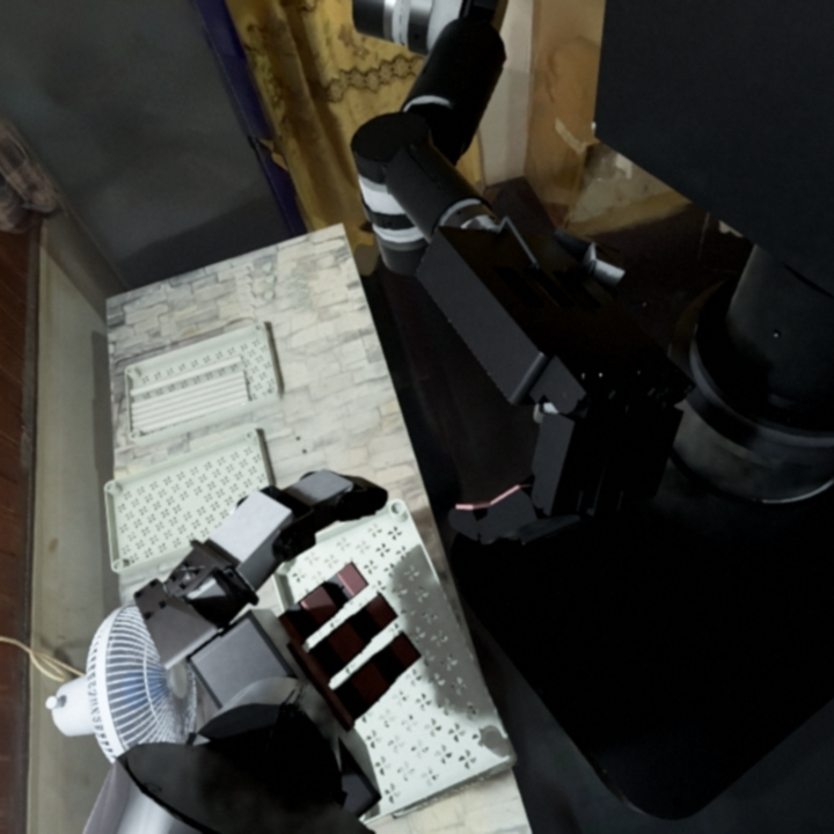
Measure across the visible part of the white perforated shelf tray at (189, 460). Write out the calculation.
True size ≈ 26.9 cm
Edge pixels: (108, 532), (269, 473)
Size in pixels = √((269 - 108)² + (532 - 473)²) = 171 px
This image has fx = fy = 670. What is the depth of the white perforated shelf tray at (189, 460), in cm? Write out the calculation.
Depth = focal length · true size / size in pixels = 670 · 26.9 / 171 = 105.4 cm
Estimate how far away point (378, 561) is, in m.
0.700
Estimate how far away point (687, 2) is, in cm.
30.9
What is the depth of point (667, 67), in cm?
34.1
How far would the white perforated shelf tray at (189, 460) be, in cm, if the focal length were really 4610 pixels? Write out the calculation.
Depth = focal length · true size / size in pixels = 4610 · 26.9 / 171 = 725.2 cm
